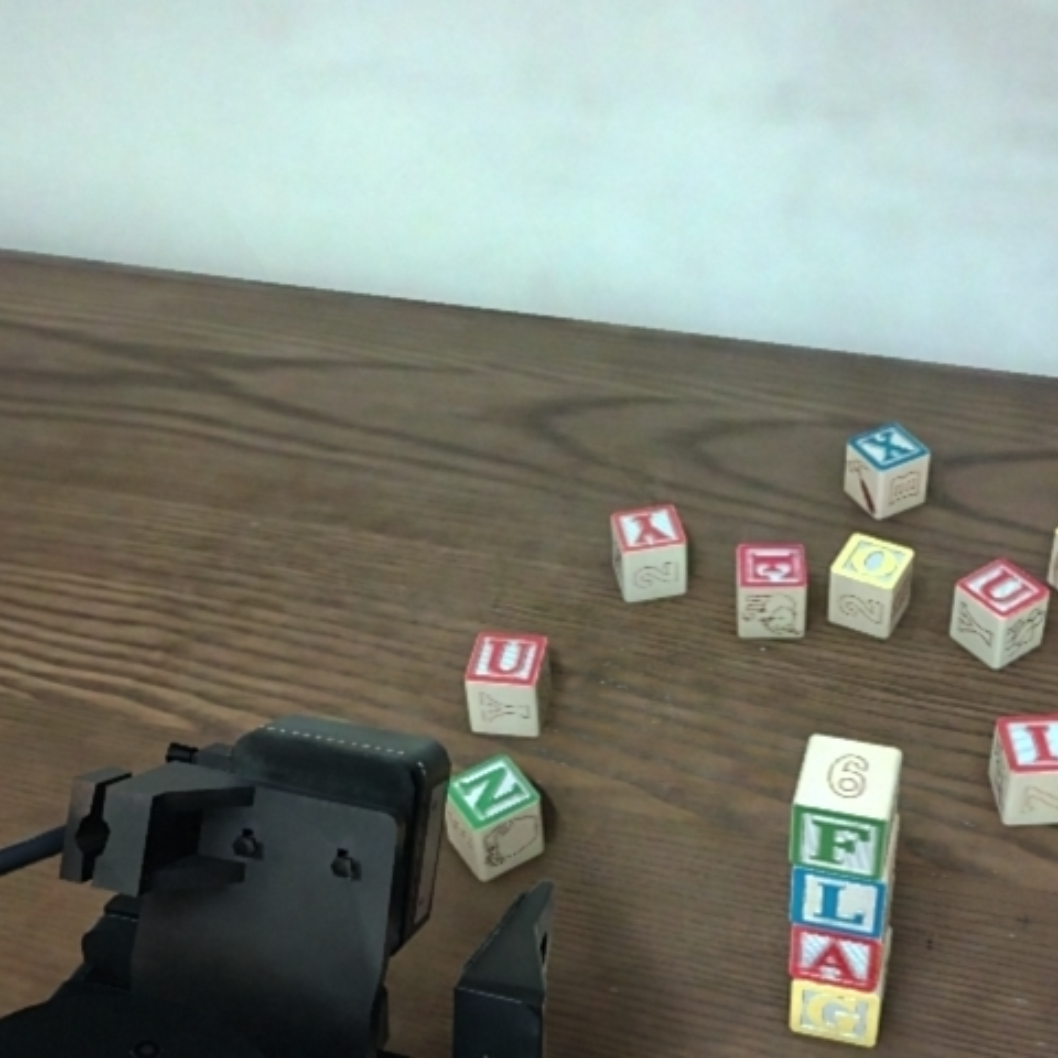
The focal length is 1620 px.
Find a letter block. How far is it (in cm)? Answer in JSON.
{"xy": [768, 591], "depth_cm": 71.0}
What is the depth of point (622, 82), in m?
0.842
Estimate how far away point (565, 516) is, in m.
0.799
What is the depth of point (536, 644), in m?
0.683
